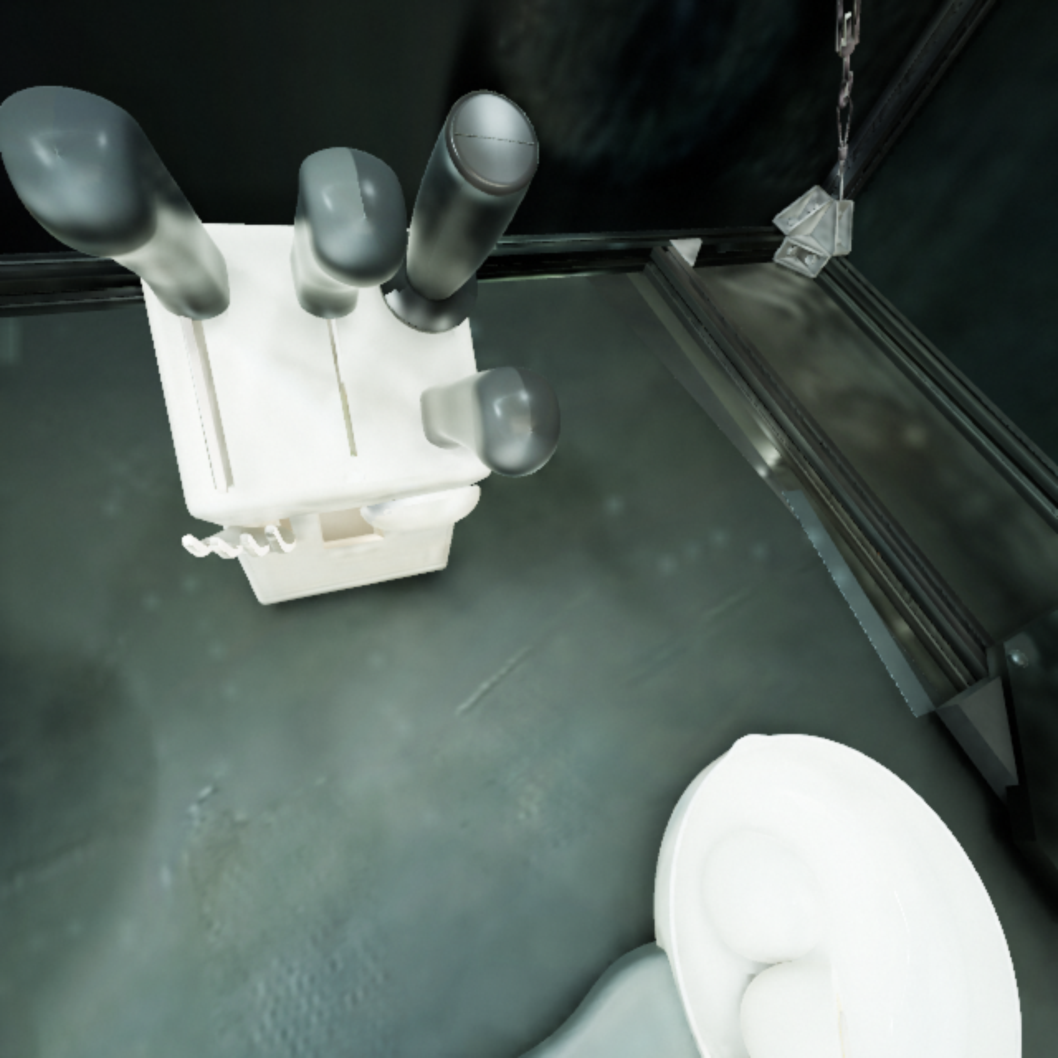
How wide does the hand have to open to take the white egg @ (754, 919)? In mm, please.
39 mm wide.
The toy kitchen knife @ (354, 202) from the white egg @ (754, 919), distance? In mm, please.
I get 218 mm.
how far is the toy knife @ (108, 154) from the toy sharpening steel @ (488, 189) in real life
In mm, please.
Around 47 mm, point to point.
